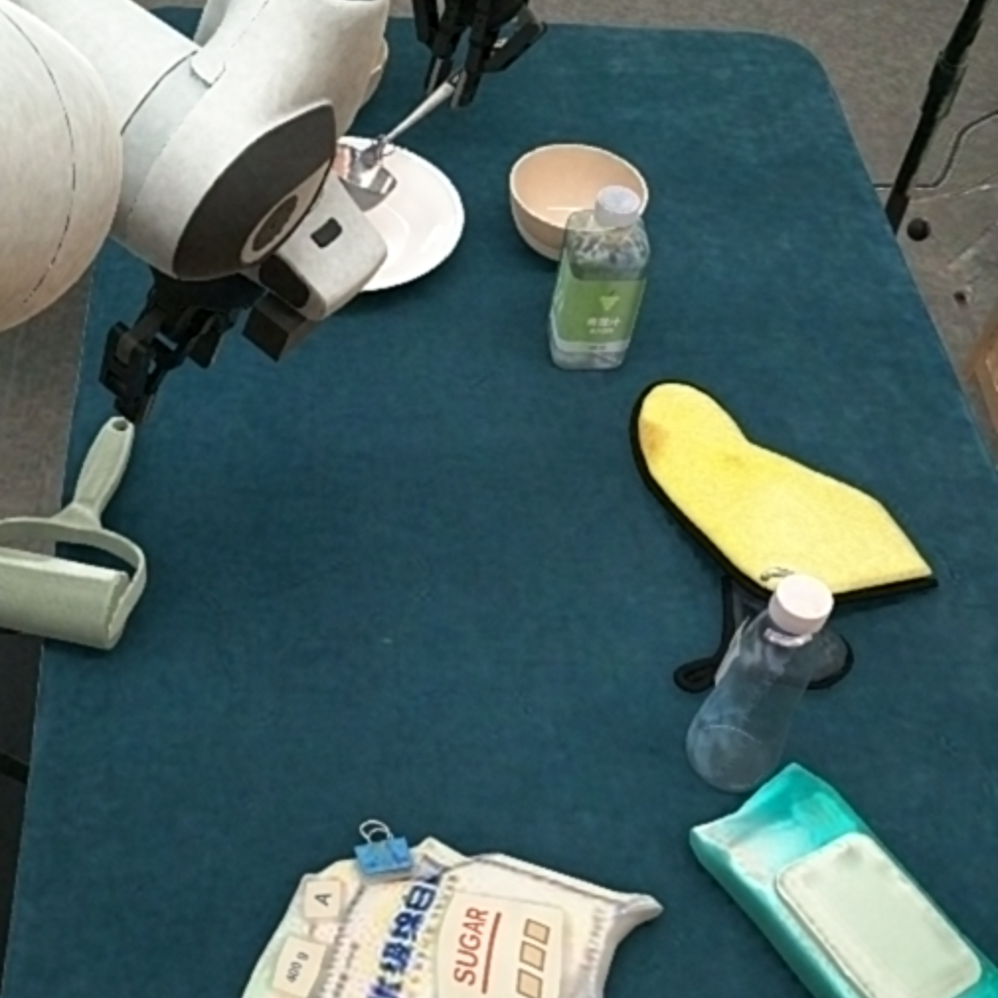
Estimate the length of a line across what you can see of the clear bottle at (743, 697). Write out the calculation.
Actual span: about 5.3 cm
Endpoints: (715, 683), (790, 720)
Span in pixels = sqrt((790 - 715)^2 + (720 - 683)^2) = 84 px
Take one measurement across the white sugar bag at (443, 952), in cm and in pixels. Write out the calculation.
Actual span: about 18.7 cm
Endpoints: (288, 909), (602, 996)
Span in pixels = sqrt((602 - 288)^2 + (996 - 909)^2) = 326 px
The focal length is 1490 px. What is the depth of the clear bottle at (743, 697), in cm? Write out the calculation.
Distance = focal length * actual span / span in pixels = 1490 * 5.3 / 84 = 94.0 cm
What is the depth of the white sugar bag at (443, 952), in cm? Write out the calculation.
Distance = focal length * actual span / span in pixels = 1490 * 18.7 / 326 = 85.5 cm
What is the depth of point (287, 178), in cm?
66.1
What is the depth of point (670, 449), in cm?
113.1
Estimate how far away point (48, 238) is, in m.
0.422
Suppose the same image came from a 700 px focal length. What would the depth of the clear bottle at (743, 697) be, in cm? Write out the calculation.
Distance = focal length * actual span / span in pixels = 700 * 5.3 / 84 = 44.2 cm
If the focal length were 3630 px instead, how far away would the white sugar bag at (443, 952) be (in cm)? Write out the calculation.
Distance = focal length * actual span / span in pixels = 3630 * 18.7 / 326 = 208.2 cm
